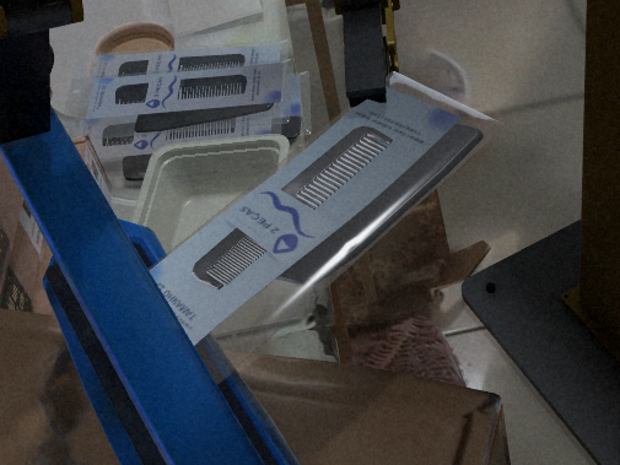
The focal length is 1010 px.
the comb packet at [376, 165] depth - 51.7 cm
the surface at [604, 173] distance from viewpoint - 134.7 cm
the surface at [103, 221] ↔ the comb packet at [376, 165] distance - 16.3 cm
depth to the surface at [23, 287] - 74.2 cm
closer to viewer the surface at [494, 298] vs the surface at [432, 442] - the surface at [432, 442]
the surface at [575, 387] observed depth - 153.4 cm
sensor-to-surface at [103, 221] distance - 40.7 cm
